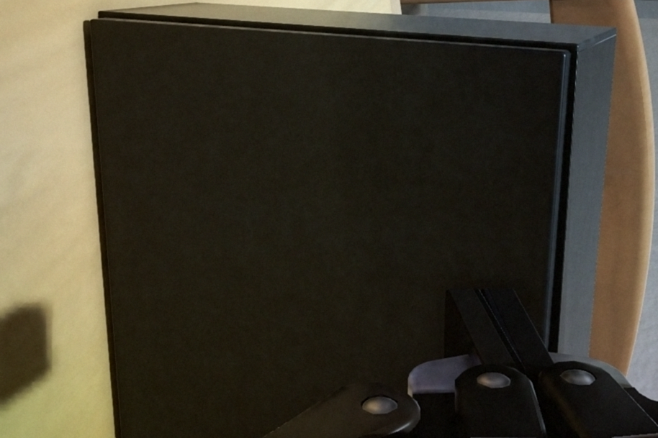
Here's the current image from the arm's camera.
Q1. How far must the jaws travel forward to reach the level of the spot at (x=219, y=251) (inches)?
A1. 2.8 inches

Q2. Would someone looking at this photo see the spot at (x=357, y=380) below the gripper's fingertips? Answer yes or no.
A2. Yes

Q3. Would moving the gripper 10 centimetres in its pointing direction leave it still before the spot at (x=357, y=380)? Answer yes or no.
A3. No

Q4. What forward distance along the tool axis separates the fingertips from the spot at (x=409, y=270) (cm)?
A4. 4.1 centimetres

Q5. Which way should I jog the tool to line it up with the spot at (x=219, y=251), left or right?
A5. Left

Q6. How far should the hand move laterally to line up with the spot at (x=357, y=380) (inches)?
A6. 0.9 inches to the left

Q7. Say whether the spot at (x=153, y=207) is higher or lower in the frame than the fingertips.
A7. Higher

